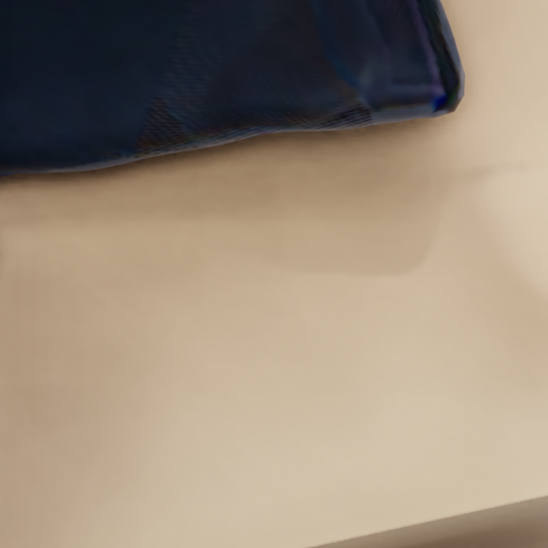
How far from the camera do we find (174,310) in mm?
208

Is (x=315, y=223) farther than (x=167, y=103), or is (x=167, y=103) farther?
(x=315, y=223)

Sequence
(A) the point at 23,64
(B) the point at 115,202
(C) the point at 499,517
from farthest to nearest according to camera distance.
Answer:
(C) the point at 499,517 → (B) the point at 115,202 → (A) the point at 23,64

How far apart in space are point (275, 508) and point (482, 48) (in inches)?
5.99

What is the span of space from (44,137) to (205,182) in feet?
0.154

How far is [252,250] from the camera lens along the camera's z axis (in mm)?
214

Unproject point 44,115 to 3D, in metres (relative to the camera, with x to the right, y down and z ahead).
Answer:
(-0.058, -0.040, 0.189)

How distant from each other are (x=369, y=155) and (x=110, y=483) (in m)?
0.117

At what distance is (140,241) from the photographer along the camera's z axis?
21.0 centimetres

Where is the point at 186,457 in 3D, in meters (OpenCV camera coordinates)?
(-0.023, 0.048, 0.202)

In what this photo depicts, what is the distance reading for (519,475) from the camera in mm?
216

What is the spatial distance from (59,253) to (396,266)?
95mm

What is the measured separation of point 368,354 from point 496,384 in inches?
1.52

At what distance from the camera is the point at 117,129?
19.2 cm

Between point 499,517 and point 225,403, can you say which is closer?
point 225,403

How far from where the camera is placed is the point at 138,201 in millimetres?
211

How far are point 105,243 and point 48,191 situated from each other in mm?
21

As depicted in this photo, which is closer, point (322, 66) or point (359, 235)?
point (322, 66)

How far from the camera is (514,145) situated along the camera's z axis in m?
0.234

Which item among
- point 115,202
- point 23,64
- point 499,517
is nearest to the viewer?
point 23,64

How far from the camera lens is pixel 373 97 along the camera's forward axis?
19.5cm

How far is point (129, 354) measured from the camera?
204 mm

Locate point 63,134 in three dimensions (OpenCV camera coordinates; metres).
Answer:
(-0.053, -0.035, 0.190)
